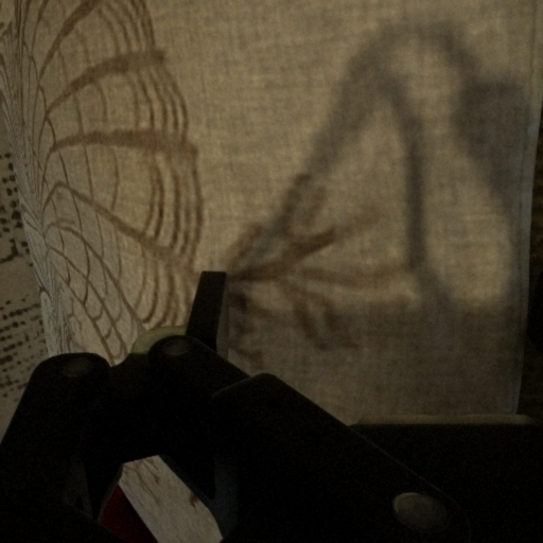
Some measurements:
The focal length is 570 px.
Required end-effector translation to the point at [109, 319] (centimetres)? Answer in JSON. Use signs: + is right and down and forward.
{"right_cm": -9.4, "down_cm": 3.7, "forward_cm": 4.1}
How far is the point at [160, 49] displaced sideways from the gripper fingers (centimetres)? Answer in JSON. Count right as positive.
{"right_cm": -6.2}
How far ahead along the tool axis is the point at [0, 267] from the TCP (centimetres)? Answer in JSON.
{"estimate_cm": 24.2}
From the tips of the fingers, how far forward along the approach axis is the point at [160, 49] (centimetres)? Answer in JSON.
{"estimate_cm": 2.0}
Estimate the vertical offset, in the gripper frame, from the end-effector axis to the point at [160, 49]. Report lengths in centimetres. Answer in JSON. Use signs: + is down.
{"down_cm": -6.4}
